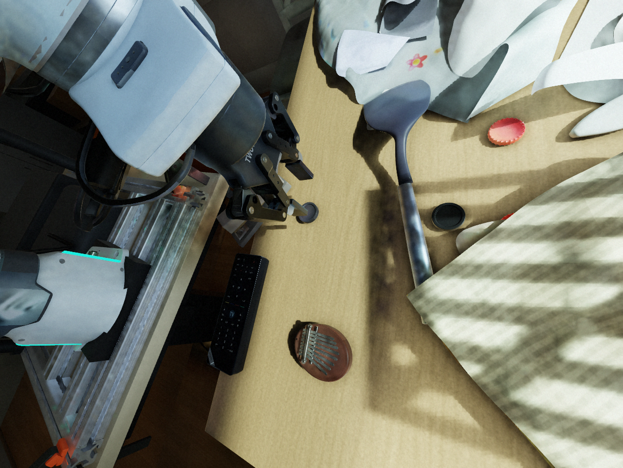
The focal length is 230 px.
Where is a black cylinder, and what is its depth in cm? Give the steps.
Pixel: (452, 221)
Endpoints: (448, 202), (448, 231)
Apparent span = 231 - 202 = 29 px
Real span: about 3.3 cm
Depth = focal length * real span / apparent span = 230 * 3.3 / 29 = 26.2 cm
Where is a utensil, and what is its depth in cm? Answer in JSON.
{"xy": [404, 113], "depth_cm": 28.8}
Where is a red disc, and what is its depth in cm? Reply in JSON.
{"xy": [503, 135], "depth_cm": 25.3}
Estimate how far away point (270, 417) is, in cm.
28.3
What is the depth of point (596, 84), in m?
0.232
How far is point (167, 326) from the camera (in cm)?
43.6
